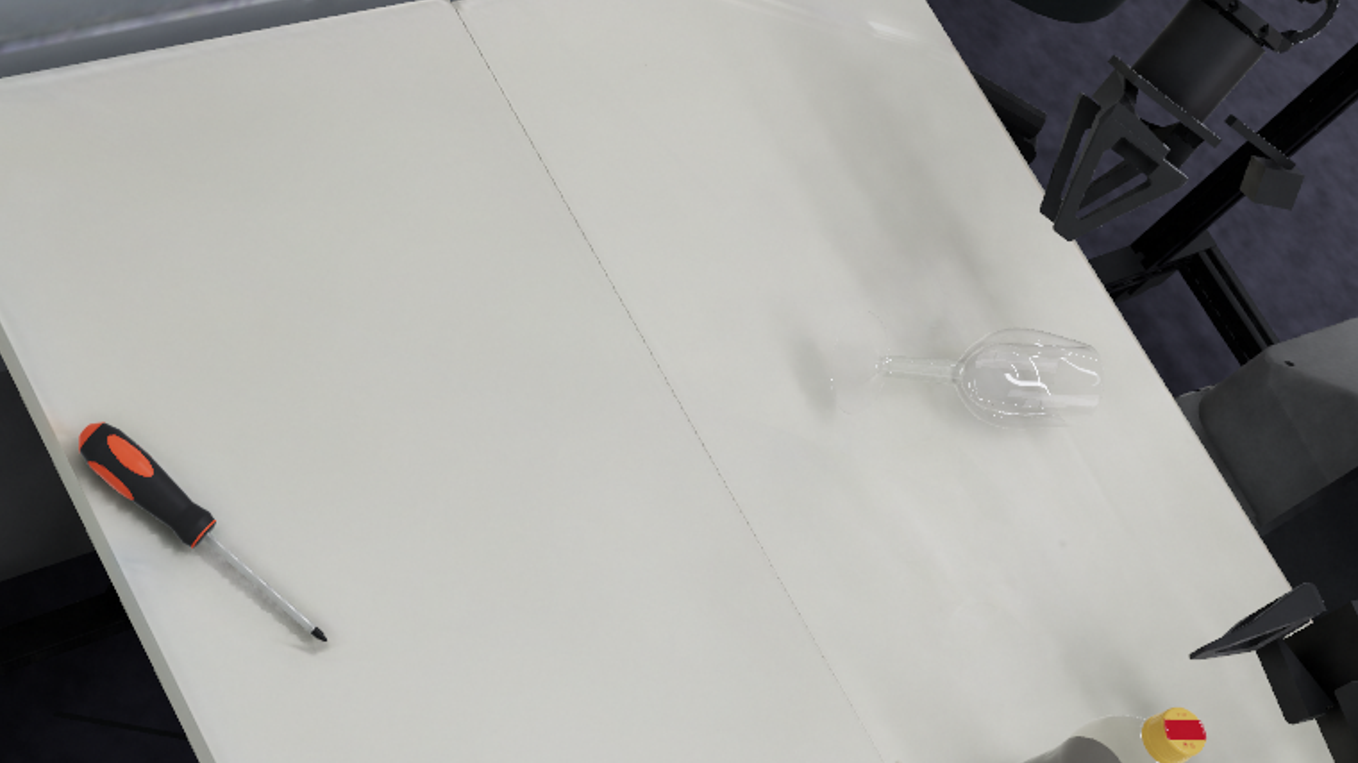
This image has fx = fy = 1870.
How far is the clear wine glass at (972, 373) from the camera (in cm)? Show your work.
Actual size: about 18.6 cm
Endpoints: (831, 360), (1103, 385)
Size in the image = sqrt((1103 - 831)^2 + (385 - 360)^2) = 273 px
Depth = focal length * actual size / size in the image = 1870 * 18.6 / 273 = 127.4 cm
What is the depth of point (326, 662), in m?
1.071
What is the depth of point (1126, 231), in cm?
255.5
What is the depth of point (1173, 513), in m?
1.328
